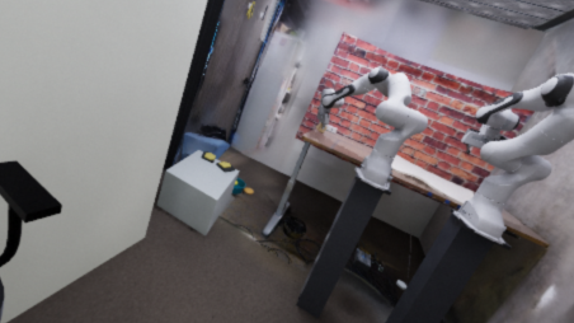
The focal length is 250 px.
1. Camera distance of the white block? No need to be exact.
It's about 6ft away.
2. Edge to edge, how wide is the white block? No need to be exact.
About 2ft.
